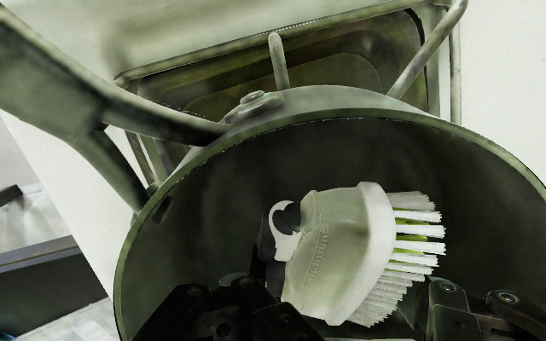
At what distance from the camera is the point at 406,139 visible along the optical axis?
0.541 feet

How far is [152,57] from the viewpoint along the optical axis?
0.634 ft

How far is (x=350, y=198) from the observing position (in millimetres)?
120

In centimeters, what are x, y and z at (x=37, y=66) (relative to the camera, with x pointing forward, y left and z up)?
(6.9, 5.4, 2.4)

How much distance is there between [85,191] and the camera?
8.64 inches

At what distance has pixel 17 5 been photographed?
17.1 centimetres

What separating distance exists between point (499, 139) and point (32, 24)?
1.023 feet

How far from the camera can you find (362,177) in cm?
17.9

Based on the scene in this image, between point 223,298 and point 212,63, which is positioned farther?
point 212,63

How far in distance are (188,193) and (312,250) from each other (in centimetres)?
8.5

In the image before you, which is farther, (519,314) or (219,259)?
(219,259)

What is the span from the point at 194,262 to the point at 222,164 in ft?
0.209

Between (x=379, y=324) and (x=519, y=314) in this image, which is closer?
(x=519, y=314)

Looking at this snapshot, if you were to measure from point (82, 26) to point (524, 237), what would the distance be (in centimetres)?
25.1

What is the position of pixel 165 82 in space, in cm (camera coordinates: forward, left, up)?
(20.4, 7.3, 6.0)

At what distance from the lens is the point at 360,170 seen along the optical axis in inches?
6.96

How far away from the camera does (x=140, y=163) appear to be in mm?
217

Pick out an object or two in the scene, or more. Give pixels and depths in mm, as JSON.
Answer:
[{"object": "stove grate", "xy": [452, 16], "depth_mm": 150}, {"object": "scrub brush", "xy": [323, 243], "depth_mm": 117}]
